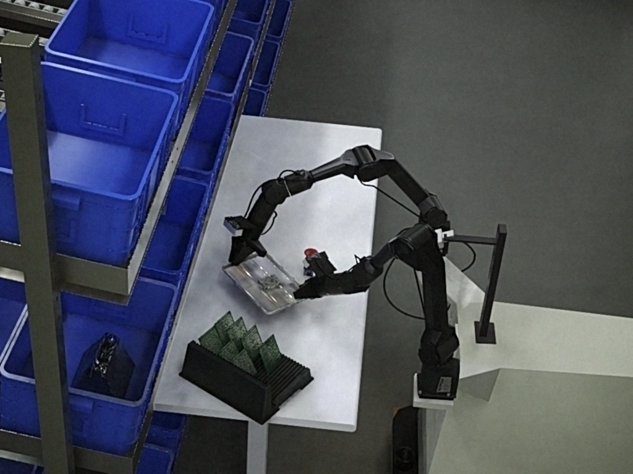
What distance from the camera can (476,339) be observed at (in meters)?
3.01

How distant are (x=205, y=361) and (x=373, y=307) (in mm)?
1554

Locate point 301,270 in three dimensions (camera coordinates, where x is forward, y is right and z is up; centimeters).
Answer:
(312.5, -4.3, -9.5)

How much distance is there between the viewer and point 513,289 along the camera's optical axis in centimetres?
430.6

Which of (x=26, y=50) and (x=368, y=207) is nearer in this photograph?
(x=26, y=50)

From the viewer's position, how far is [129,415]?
2.44m

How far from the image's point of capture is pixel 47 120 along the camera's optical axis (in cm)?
249.8

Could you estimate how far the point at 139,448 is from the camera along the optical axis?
8.359 ft

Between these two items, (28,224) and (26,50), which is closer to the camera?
(26,50)

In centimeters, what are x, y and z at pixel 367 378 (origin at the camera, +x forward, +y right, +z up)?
(385.3, 17.7, -49.1)

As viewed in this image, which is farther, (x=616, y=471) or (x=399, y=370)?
(x=399, y=370)

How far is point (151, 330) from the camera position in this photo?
111.77 inches

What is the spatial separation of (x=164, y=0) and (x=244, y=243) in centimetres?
67.0

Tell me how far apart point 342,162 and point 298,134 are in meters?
0.78

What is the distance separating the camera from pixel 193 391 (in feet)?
8.90

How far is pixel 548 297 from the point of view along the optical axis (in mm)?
4279

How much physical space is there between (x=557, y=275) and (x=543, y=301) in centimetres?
18.7
